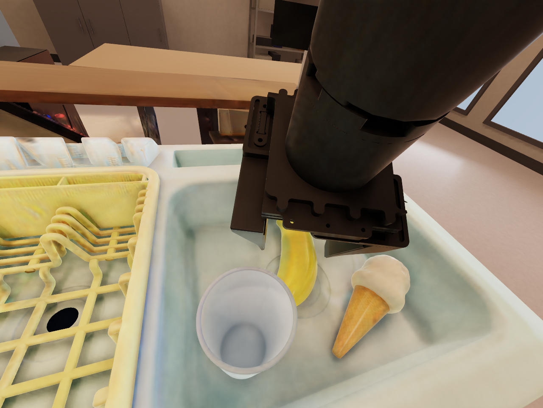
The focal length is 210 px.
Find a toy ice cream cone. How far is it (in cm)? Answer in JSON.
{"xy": [376, 298], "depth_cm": 16.0}
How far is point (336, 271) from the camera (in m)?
0.209
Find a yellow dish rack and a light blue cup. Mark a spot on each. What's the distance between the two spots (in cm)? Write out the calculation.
Yellow dish rack: pixel (57, 208), depth ~ 16.2 cm
Light blue cup: pixel (236, 307), depth ~ 14.5 cm
Difference across the image ~ 15.5 cm
Depth difference = 16.2 - 14.5 = 1.7 cm
Total distance = sqrt(difference across the image**2 + depth difference**2) = sqrt(15.5**2 + 1.7**2) = 15.6 cm
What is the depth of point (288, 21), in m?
0.131
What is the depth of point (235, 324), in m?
0.159
